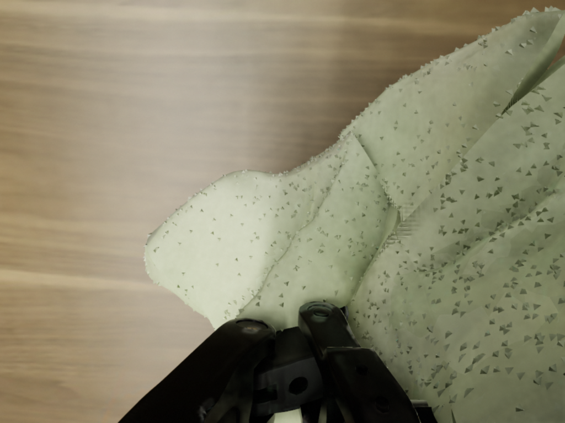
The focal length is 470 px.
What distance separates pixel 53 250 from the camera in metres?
0.311

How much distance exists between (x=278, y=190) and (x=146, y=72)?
0.147 meters

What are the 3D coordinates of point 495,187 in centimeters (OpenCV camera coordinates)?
(5.3, -0.6, 11.9)

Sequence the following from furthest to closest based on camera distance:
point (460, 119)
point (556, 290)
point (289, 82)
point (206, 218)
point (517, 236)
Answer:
point (289, 82) > point (206, 218) > point (460, 119) > point (517, 236) > point (556, 290)

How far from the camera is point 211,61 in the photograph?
0.902ft

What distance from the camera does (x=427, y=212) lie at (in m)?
0.130

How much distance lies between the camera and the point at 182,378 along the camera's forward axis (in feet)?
0.325

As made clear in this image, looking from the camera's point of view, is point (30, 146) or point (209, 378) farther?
point (30, 146)

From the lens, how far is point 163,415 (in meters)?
0.089

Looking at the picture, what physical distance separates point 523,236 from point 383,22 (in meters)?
0.196

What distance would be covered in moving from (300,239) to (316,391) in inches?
1.63

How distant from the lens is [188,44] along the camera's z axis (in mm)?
273

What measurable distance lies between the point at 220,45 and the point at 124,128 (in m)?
0.076

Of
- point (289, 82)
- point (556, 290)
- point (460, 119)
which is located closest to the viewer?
point (556, 290)

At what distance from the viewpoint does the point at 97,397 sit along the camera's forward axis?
1.118 ft

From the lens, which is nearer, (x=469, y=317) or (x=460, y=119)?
(x=469, y=317)

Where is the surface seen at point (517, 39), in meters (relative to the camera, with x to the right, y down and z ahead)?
(0.056, -0.041, 0.113)

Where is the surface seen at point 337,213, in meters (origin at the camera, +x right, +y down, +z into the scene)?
(0.017, 0.001, 0.143)

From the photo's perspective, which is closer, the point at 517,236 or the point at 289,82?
the point at 517,236

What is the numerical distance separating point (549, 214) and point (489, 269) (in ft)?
0.056

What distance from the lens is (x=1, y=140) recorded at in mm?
292

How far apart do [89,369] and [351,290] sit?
267 millimetres

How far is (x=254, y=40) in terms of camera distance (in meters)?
0.271
